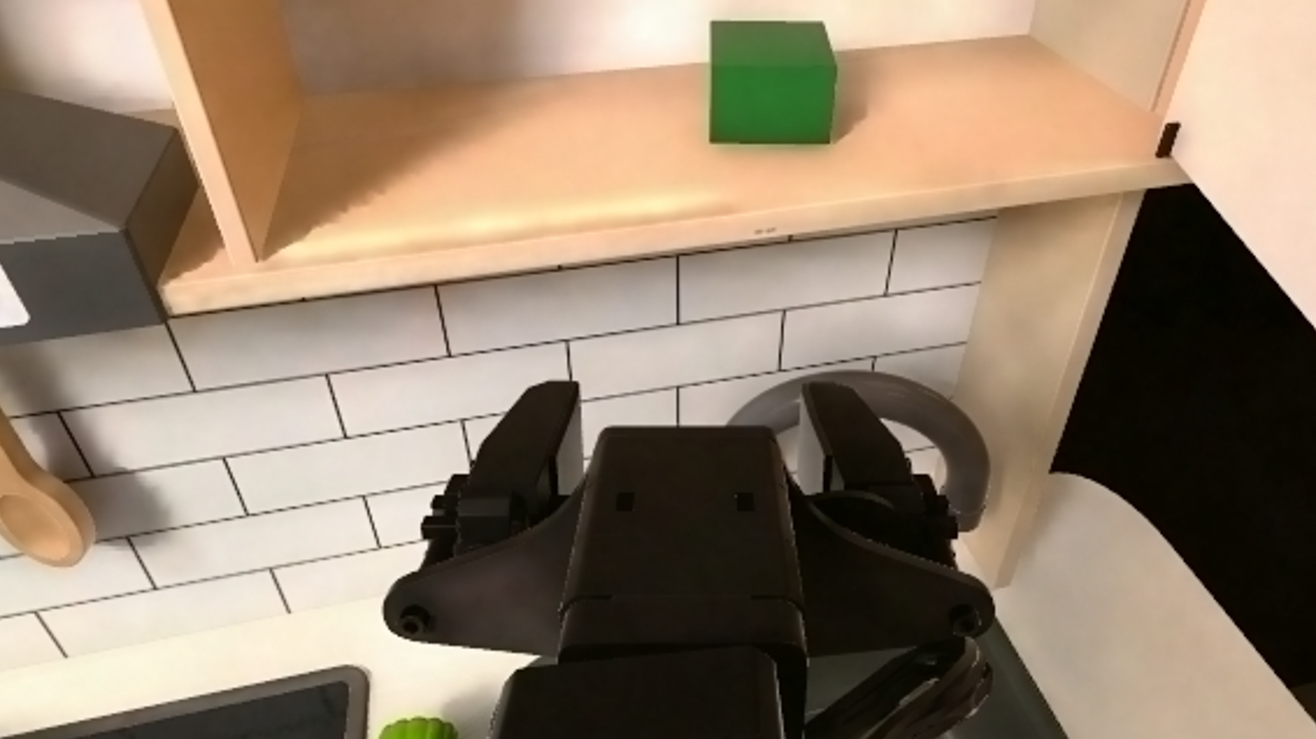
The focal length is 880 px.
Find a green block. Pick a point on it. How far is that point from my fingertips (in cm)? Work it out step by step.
Where the fingertips would meet: at (691, 419), depth ≈ 20.6 cm
Green block: at (768, 61), depth ≈ 26.1 cm
Forward = object depth − fingertip depth = 26.1 − 20.6 = 5.5 cm
Right of the fingertips ≈ 2.2 cm
Down from the fingertips ≈ -9.6 cm
Total distance = √(forward² + right² + down²) = √(5.5² + 2.2² + (-9.6)²) = 11.3 cm
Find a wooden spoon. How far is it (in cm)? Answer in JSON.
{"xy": [1, 463], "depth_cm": 31.9}
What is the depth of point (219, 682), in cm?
40.6
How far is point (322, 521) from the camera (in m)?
0.406
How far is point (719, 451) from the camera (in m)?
0.128
